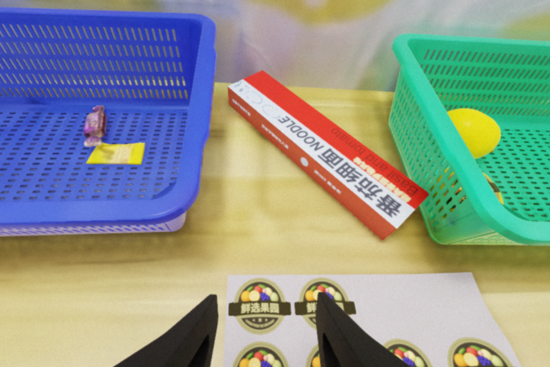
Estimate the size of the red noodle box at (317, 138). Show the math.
Actual size ~ 27.3 cm
Endpoints: (247, 76), (407, 218)
Apparent size = sqrt((407 - 247)**2 + (218 - 76)**2) = 214 px
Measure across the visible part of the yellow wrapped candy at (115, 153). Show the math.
Actual size ~ 6.0 cm
Endpoints: (91, 153), (143, 153)
Apparent size = 143 - 91 = 52 px
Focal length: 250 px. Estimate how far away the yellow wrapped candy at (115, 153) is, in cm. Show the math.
Distance from the camera = focal length * actual size / apparent size = 250 * 6.0 / 52 = 28.8 cm
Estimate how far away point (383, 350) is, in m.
0.062
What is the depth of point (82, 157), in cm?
30.5
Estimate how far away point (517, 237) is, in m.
0.166
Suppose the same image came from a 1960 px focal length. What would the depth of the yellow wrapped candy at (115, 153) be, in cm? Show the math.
Distance from the camera = focal length * actual size / apparent size = 1960 * 6.0 / 52 = 226.2 cm
